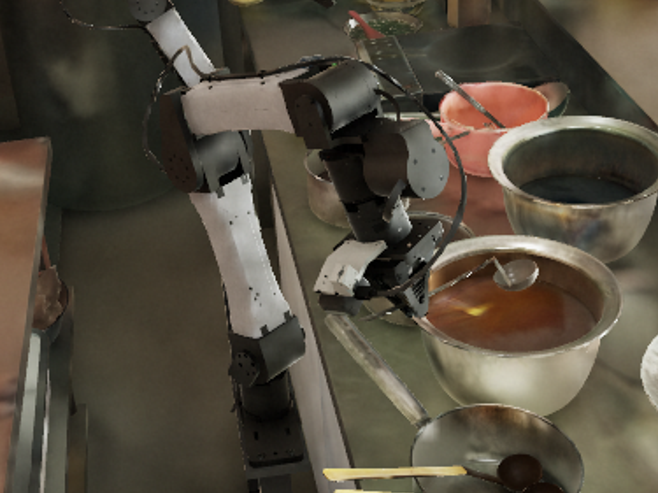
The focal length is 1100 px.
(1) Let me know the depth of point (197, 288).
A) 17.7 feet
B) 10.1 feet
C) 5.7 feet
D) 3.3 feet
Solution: B) 10.1 feet
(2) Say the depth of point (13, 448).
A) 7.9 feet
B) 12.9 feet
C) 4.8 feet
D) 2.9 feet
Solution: C) 4.8 feet
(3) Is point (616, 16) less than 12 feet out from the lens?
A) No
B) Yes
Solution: B) Yes
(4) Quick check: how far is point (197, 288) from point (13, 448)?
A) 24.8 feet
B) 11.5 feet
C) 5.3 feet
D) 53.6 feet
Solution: C) 5.3 feet
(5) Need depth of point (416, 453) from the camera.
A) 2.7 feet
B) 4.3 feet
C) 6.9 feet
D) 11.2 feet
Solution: B) 4.3 feet
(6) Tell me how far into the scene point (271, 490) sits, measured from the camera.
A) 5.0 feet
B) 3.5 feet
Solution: A) 5.0 feet
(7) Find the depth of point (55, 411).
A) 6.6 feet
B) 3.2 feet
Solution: A) 6.6 feet
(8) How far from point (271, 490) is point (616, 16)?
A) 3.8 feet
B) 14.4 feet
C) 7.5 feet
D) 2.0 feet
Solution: A) 3.8 feet
